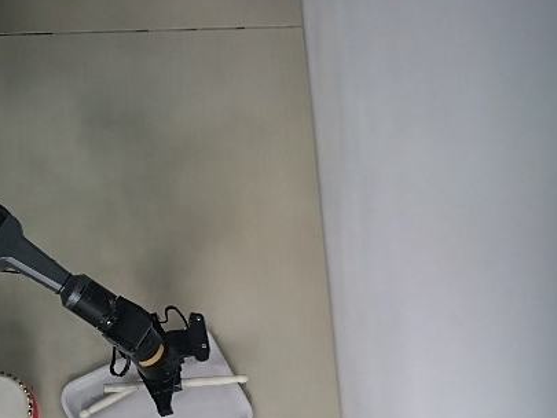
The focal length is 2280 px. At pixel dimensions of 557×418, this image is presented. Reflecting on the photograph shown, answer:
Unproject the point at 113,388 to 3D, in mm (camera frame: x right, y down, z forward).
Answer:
(-256, 278, 3528)

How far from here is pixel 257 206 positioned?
3746mm

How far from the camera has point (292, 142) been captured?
149.62 inches

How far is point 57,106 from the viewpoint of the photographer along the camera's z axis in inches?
149.53

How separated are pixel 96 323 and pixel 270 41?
753mm

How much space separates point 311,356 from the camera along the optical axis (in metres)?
3.642

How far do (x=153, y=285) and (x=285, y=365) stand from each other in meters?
0.251

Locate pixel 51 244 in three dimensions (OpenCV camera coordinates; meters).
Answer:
(-0.368, 0.057, 3.693)

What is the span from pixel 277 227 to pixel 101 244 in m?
0.289

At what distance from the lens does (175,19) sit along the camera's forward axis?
12.733 ft

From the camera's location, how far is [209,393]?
3.601 metres

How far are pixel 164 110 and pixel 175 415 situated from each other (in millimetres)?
541

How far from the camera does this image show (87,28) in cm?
386.3

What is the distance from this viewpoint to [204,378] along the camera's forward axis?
355.5 cm

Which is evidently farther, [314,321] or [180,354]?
[314,321]

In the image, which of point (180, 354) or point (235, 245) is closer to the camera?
point (180, 354)

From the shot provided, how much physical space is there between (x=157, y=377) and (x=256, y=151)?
505 millimetres

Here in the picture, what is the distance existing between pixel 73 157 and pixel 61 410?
0.442m

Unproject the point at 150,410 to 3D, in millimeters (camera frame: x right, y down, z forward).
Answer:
(-201, 317, 3582)

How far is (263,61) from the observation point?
12.667 ft

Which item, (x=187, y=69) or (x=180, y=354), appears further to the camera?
(x=187, y=69)
